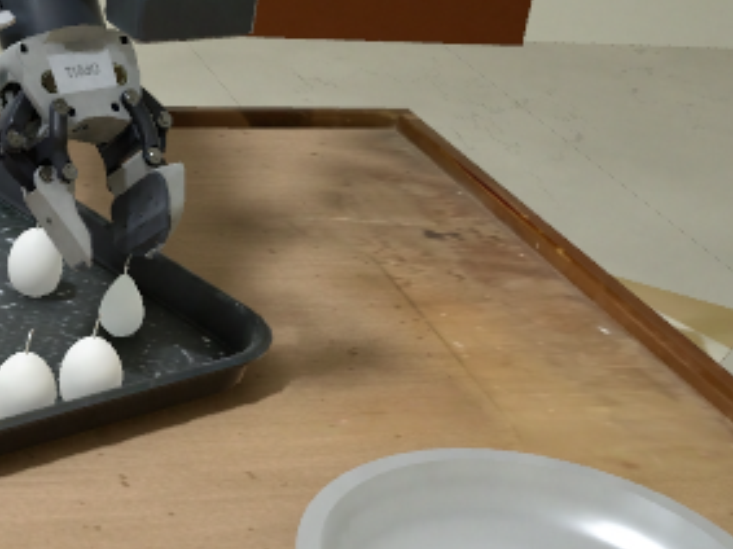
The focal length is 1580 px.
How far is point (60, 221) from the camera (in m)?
0.80
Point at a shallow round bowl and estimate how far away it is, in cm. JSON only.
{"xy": [431, 529], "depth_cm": 73.1}
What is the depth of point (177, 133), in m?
1.21
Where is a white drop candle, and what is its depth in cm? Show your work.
Location: (125, 299)
Edge pixels: (109, 287), (131, 332)
Size in the image = sqrt((131 - 109)**2 + (332 - 287)**2) = 50 px
Physical size ~ 2.8 cm
Depth = focal length * physical size / size in the image = 1580 * 2.8 / 50 = 88.5 cm
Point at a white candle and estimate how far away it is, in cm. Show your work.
Location: (102, 371)
Edge pixels: (62, 366), (113, 349)
Size in the image = sqrt((113 - 62)**2 + (366 - 349)**2) = 54 px
Physical size ~ 2.7 cm
Depth = focal length * physical size / size in the image = 1580 * 2.7 / 54 = 79.0 cm
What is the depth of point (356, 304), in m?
0.96
